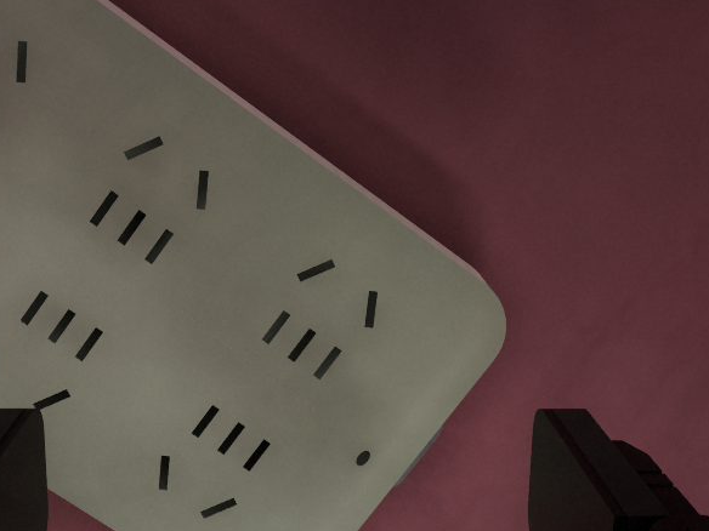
The estimated depth of point (345, 353) from the camera is 20.4 centimeters.
The distance between the lens and point (407, 317) is 20.3 centimeters.
The z-distance from the camera to point (98, 375) is 20.2 centimeters.
The real-world distance between point (156, 463) and point (345, 353) is approximately 4.6 centimeters.
